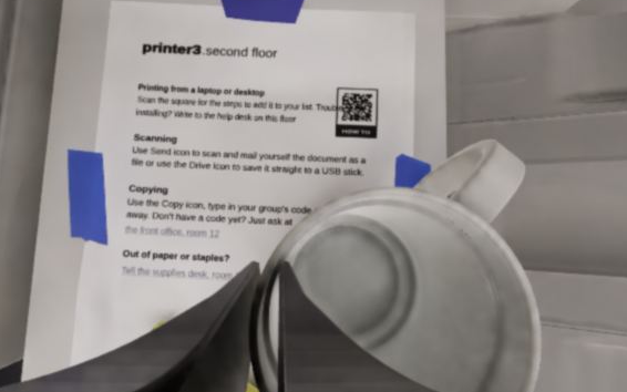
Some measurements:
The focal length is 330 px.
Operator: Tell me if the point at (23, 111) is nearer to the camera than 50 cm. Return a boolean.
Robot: true
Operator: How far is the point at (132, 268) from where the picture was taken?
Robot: 20.8 cm
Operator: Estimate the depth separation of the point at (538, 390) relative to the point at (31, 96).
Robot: 5.2 cm
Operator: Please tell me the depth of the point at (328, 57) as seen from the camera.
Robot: 23.0 cm
